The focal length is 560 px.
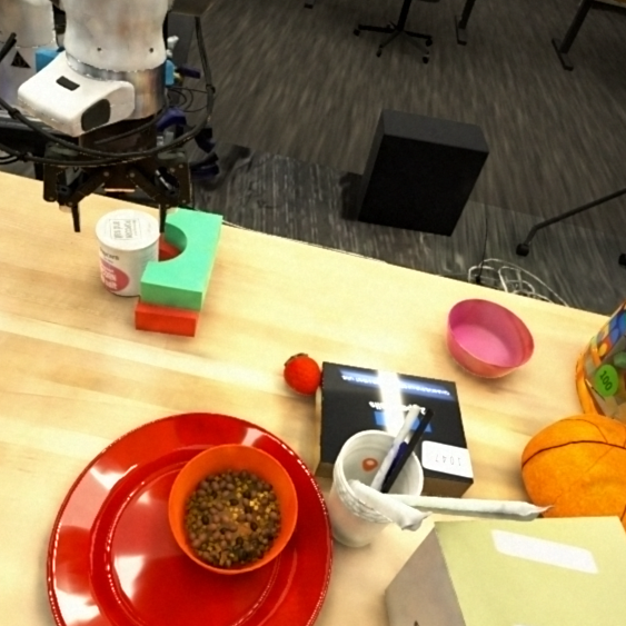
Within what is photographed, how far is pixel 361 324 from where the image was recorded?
2.601 ft

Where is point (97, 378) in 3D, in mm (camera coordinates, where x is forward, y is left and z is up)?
(653, 250, -75)

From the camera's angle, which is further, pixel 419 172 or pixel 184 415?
pixel 419 172

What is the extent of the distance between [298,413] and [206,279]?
0.651 ft

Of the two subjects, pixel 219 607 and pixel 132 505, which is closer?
pixel 219 607

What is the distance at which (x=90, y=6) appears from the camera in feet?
1.37

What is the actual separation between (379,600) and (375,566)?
0.101 ft

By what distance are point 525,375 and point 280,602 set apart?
0.45 metres

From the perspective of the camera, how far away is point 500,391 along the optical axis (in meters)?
0.76

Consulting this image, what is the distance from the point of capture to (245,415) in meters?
0.66

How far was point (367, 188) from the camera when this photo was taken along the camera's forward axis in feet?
8.10

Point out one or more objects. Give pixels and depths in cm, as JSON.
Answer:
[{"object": "black pen", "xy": [409, 445], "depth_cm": 53.5}, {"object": "white rod", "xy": [522, 512], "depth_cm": 37.5}, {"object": "pink bowl", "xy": [480, 353], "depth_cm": 79.7}]

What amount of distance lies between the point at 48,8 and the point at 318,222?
5.362ft

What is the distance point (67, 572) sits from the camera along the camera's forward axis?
50.0cm

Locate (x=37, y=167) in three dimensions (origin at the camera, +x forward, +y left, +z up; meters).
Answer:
(1.237, 0.625, 0.331)

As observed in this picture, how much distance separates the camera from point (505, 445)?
2.314 ft

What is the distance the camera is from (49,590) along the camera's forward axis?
19.06 inches

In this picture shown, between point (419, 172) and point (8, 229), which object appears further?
point (419, 172)
